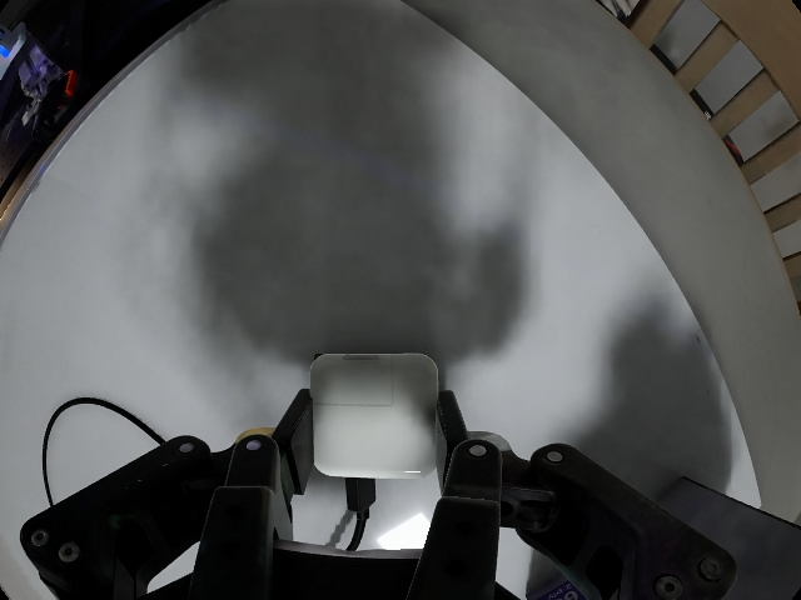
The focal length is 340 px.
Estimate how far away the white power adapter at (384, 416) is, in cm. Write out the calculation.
Physical size ≈ 4.1 cm
Edge pixels: (312, 416), (435, 416)
Apparent size = 435 − 312 = 123 px
Distance = focal length × physical size ÷ apparent size = 340 × 4.1 ÷ 123 = 11.3 cm
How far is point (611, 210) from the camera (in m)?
0.147
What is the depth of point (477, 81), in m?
0.153
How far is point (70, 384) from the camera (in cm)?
13.7
